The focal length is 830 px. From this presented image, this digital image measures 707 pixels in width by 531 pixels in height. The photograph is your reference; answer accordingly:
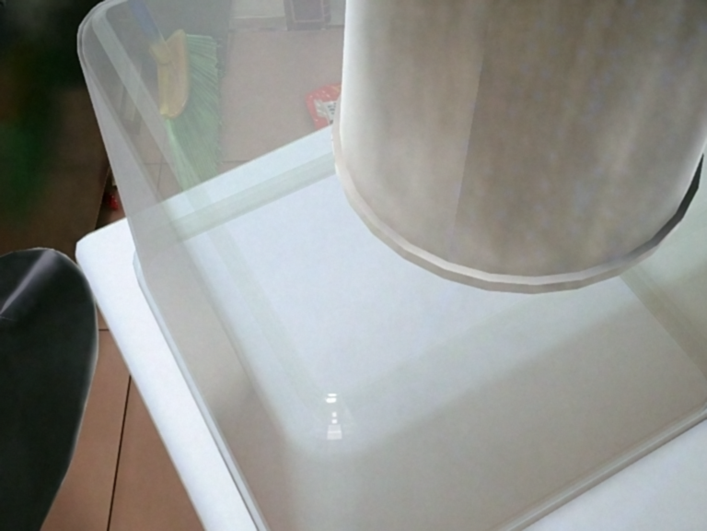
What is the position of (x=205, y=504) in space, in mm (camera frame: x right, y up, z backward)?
(-54, -87, -301)

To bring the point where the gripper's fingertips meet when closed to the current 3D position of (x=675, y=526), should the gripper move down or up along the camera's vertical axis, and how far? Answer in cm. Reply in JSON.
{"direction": "down", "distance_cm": 9.0}

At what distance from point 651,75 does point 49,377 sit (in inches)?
4.08

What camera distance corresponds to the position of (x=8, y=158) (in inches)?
37.21

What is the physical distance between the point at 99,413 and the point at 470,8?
1.08 meters

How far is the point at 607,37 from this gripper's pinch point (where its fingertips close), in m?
0.06

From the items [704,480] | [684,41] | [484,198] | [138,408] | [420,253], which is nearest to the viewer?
[684,41]

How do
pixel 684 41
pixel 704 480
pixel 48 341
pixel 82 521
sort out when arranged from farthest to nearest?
pixel 82 521
pixel 704 480
pixel 684 41
pixel 48 341

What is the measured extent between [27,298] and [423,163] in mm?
94

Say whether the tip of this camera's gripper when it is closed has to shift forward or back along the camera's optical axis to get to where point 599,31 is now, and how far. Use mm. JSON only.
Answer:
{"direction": "forward", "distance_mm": 24}

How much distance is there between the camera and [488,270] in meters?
0.18

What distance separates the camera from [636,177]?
158 mm

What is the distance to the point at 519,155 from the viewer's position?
0.15 metres

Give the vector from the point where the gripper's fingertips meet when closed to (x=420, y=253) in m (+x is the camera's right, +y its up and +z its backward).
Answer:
(0.009, 0.005, -0.080)

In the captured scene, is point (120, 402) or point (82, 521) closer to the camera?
point (82, 521)

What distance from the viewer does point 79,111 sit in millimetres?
1150

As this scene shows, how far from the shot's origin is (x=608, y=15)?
0.12 metres

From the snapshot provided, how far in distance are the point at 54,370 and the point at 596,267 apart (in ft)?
0.41

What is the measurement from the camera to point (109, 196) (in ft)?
4.26

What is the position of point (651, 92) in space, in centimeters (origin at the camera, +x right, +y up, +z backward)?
(5.0, 2.9, -13.9)

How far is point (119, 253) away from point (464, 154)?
23.9cm

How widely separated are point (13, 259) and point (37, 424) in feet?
0.06

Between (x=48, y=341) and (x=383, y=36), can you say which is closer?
(x=48, y=341)

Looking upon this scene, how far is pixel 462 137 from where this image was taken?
0.495ft

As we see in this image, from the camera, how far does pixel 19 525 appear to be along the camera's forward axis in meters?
0.08

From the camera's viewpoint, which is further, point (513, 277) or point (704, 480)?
point (704, 480)

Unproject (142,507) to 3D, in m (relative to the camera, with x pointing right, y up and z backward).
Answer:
(-0.268, -0.307, -1.054)
